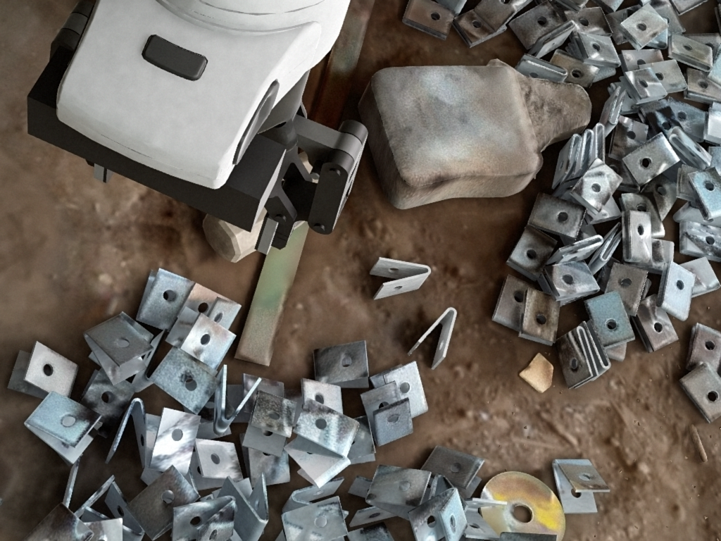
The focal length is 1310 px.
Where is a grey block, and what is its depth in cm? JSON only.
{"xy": [436, 160], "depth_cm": 104.8}
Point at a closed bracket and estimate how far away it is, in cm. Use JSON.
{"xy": [677, 287], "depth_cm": 109.8}
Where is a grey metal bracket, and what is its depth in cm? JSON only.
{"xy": [415, 276], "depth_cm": 101.8}
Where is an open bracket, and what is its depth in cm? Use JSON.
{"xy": [453, 511], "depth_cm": 90.4}
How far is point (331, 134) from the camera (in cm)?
55.6
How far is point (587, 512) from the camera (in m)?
0.997
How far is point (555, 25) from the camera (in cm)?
117.4
